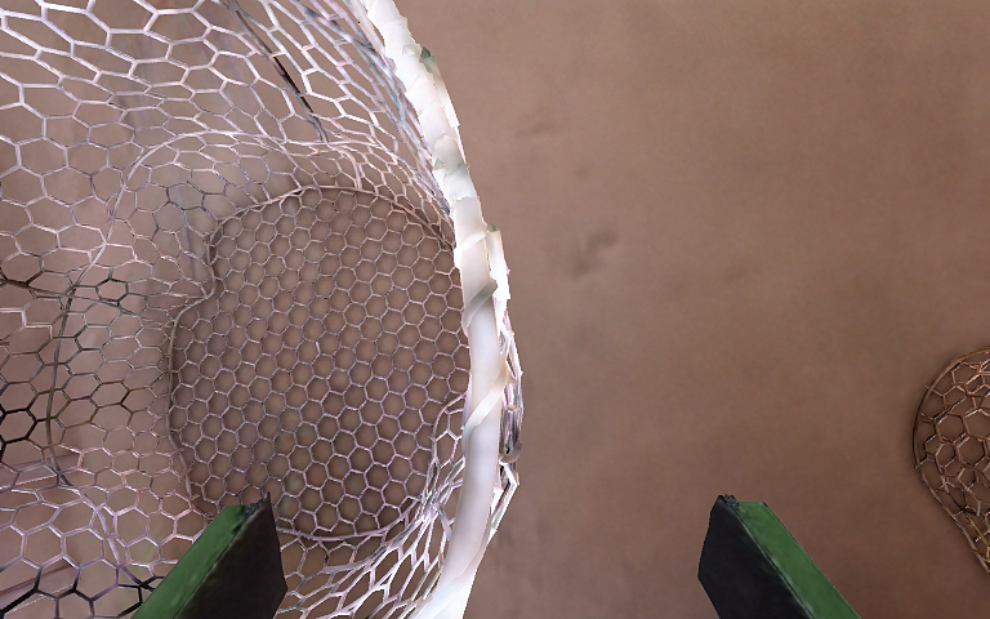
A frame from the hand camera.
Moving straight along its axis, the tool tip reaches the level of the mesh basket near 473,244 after 0.028 m.
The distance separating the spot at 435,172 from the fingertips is 0.081 m.
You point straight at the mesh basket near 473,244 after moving 0.005 m left and 0.053 m up.
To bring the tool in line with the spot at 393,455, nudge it left.
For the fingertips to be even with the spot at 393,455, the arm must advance 0.322 m.
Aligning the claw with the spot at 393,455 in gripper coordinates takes 0.130 m left and 0.260 m down.
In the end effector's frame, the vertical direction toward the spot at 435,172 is up.
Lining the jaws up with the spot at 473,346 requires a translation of 0.005 m left and 0.029 m up.
